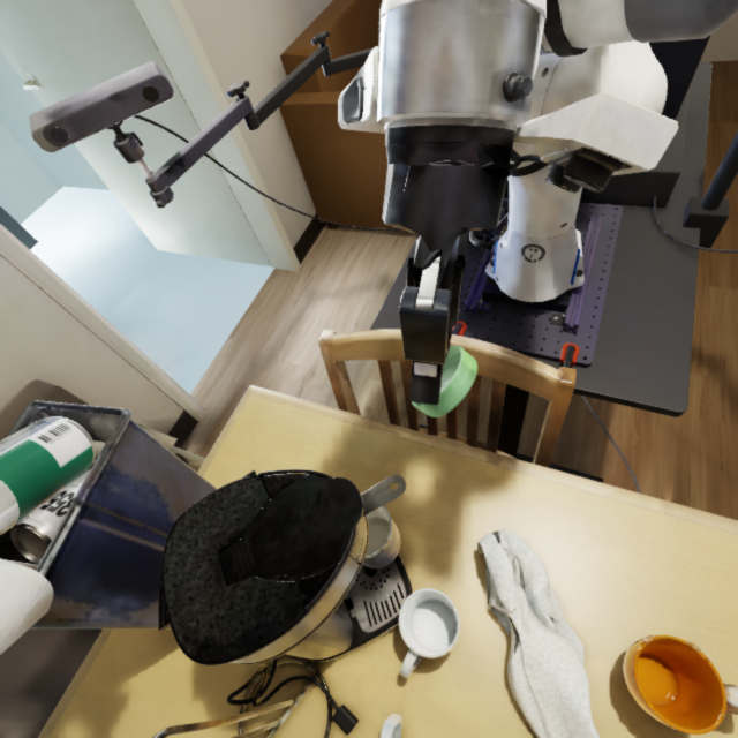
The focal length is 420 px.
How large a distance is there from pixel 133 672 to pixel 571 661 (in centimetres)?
64.0

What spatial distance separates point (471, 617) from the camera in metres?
0.61

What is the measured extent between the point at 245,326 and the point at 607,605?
1.90 m

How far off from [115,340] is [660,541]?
154.0 cm

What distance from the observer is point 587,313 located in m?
0.83

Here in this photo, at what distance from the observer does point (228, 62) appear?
1611mm

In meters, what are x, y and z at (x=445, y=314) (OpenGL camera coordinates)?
(0.041, 0.030, -0.228)

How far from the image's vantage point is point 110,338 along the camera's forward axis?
4.571ft

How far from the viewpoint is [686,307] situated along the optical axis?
2.643 ft

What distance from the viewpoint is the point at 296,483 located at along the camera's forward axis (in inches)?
17.07

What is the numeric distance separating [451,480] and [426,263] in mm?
550

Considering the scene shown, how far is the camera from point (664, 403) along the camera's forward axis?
71.4 centimetres

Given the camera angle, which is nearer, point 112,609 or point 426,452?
point 112,609

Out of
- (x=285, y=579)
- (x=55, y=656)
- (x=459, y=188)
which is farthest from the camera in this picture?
(x=55, y=656)

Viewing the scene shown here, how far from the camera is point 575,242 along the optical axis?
75.9 cm

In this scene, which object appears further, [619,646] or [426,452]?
[426,452]

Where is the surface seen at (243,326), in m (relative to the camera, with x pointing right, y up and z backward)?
(-0.633, 0.213, -2.135)
